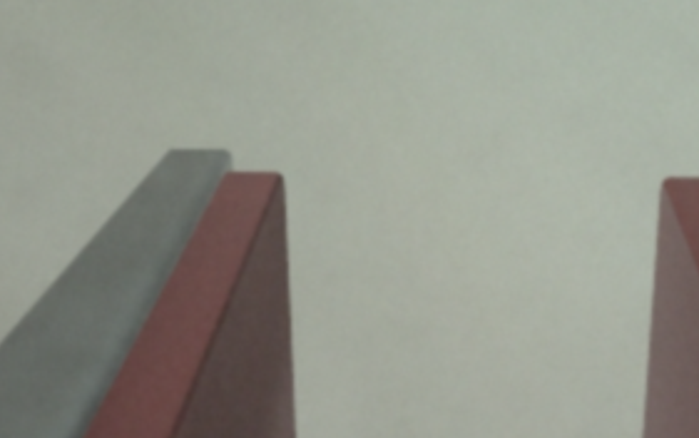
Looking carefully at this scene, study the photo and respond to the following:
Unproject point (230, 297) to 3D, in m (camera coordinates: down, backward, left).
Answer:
(0.003, -0.056, 0.005)

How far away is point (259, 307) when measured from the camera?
0.206 feet

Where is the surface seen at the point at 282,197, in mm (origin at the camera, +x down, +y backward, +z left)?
(-1, -70, 4)

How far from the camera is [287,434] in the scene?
0.239ft

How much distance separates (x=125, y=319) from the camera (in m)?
0.052

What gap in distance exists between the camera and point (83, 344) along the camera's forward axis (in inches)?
1.96

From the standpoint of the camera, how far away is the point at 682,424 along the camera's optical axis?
0.199 ft

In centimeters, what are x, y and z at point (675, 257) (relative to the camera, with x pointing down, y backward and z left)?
(0.2, -6.4, -1.6)

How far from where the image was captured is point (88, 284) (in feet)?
0.180

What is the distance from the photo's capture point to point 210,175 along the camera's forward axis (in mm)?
68

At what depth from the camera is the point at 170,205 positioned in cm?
6.4

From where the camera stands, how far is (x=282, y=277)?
0.070 meters
